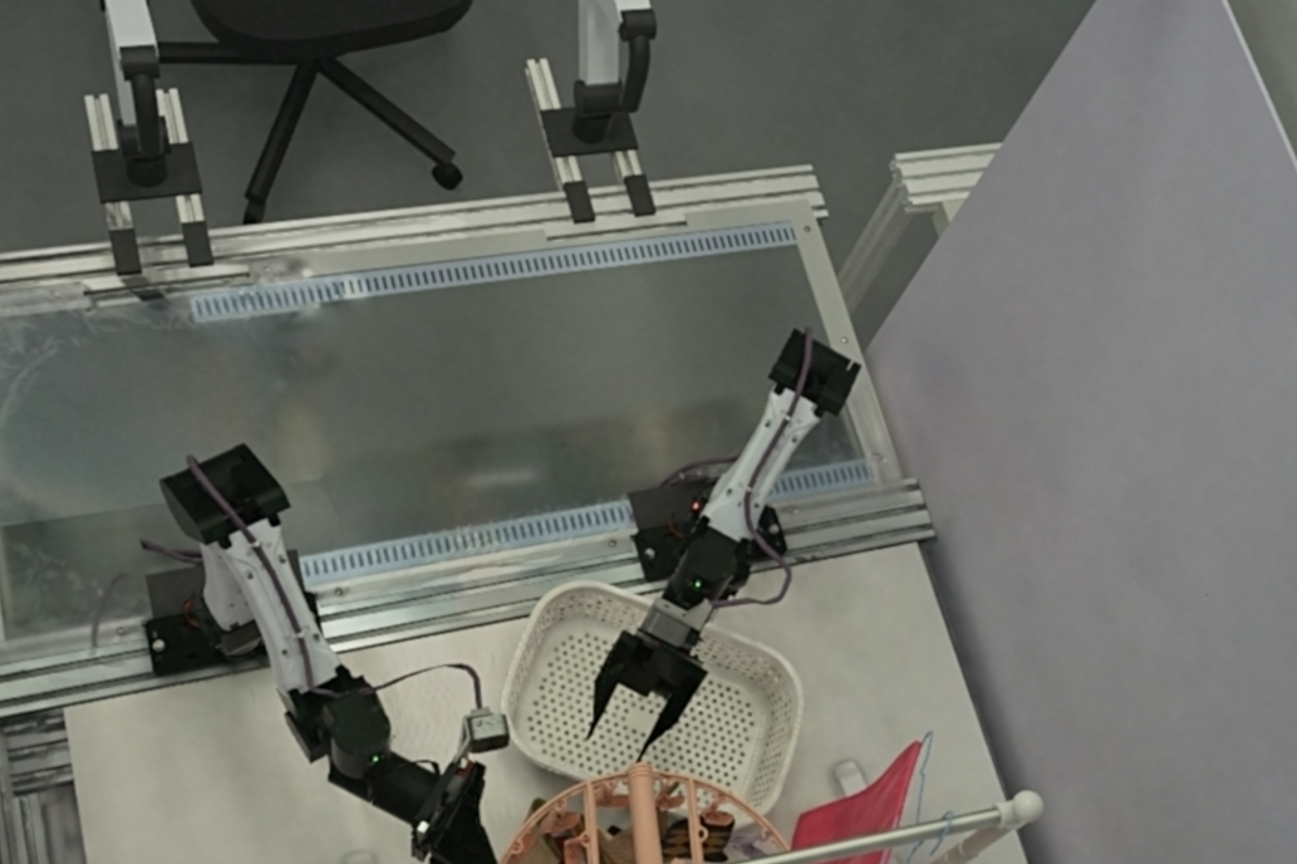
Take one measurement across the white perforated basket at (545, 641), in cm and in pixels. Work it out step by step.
Physical size ≈ 24.4 cm
Edges: (554, 771), (622, 590)
Apparent size = √((622 − 554)² + (771 − 590)²) = 193 px
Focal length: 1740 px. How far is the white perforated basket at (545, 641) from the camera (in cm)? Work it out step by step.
Distance from the camera = focal length × physical size ÷ apparent size = 1740 × 24.4 ÷ 193 = 220.0 cm
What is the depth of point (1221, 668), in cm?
181.1
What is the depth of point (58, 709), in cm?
202.6
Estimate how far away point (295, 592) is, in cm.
173.6
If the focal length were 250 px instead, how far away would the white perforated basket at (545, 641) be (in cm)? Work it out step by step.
Distance from the camera = focal length × physical size ÷ apparent size = 250 × 24.4 ÷ 193 = 31.6 cm
